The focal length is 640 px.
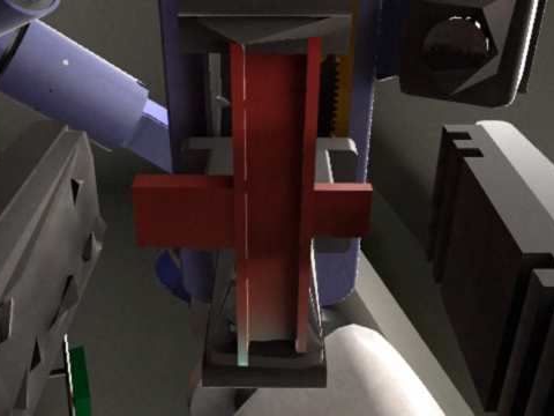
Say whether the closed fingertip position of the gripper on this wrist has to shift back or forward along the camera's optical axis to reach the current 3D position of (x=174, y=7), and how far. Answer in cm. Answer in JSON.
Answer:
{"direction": "forward", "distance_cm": 6.1}

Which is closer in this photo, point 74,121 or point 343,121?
point 343,121

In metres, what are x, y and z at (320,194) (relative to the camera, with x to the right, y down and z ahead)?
(0.005, -0.001, 0.068)

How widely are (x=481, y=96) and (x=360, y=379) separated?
12.75 inches

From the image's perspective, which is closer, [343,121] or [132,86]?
[343,121]

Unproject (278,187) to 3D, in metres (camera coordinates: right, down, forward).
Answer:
(0.000, -0.002, 0.069)

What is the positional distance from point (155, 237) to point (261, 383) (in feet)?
0.079

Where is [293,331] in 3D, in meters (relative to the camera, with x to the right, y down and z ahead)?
(0.002, 0.015, 0.079)

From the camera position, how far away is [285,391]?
1.487 ft

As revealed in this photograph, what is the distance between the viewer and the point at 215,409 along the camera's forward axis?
1.774ft

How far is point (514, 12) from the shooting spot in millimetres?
119

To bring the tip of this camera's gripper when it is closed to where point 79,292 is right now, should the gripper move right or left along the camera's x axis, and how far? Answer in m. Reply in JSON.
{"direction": "left", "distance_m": 0.019}

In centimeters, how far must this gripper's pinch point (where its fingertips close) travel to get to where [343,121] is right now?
7.1

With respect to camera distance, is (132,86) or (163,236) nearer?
(163,236)

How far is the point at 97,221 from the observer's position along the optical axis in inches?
2.73

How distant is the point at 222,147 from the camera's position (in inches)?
5.27

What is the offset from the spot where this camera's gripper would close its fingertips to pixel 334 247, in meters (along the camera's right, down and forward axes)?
(0.014, 0.011, 0.075)

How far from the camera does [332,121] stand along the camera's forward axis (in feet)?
0.460

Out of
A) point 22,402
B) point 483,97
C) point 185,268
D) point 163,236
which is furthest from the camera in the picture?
point 185,268

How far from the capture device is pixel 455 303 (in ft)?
0.204

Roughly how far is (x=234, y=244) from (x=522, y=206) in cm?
3.1

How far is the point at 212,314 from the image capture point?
84 mm

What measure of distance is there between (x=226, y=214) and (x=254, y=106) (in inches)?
0.47

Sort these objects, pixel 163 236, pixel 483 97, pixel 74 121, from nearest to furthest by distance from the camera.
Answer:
pixel 163 236, pixel 483 97, pixel 74 121

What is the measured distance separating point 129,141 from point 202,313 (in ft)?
0.583

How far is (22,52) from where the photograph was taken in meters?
0.525

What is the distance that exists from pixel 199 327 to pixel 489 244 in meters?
0.585
